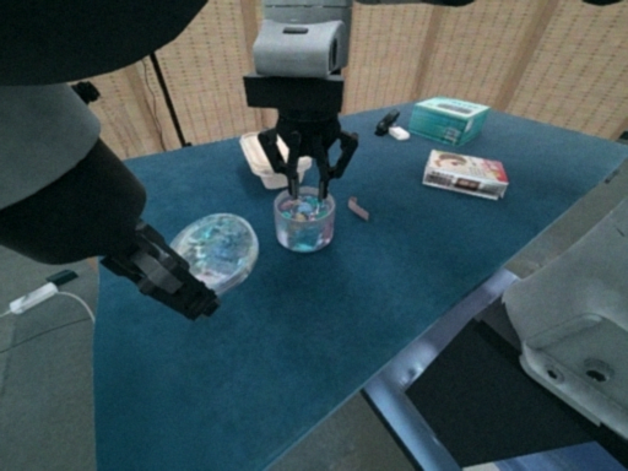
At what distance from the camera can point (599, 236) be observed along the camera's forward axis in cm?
21.7

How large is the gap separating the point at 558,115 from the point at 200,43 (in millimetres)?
1633

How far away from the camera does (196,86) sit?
3.330ft

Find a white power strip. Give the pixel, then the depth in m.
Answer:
(30, 298), 1.085 m

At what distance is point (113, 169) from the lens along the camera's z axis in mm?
141

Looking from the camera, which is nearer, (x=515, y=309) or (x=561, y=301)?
(x=561, y=301)

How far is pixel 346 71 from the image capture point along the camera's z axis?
130.4 cm

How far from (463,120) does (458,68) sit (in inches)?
36.18

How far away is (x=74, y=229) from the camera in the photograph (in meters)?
0.128

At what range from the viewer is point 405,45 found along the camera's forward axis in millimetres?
1297

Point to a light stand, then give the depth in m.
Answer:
(164, 90), 0.746 m

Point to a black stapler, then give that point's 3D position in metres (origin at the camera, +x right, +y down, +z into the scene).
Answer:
(395,114), at (0.260, -0.385, 0.772)

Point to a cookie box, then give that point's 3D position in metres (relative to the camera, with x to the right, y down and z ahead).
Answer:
[447,168], at (0.287, -0.144, 0.522)

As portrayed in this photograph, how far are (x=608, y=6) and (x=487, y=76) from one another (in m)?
0.404

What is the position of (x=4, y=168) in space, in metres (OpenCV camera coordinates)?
(-0.122, -0.026, 0.096)

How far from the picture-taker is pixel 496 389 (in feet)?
1.046

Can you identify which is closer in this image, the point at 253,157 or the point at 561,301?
the point at 561,301

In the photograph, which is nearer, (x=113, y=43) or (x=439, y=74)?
(x=113, y=43)

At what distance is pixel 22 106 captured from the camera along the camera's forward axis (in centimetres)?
9.6

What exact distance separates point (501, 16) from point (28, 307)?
8.243 feet

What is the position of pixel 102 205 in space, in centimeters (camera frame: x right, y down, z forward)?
(-11.7, -1.7, 13.4)
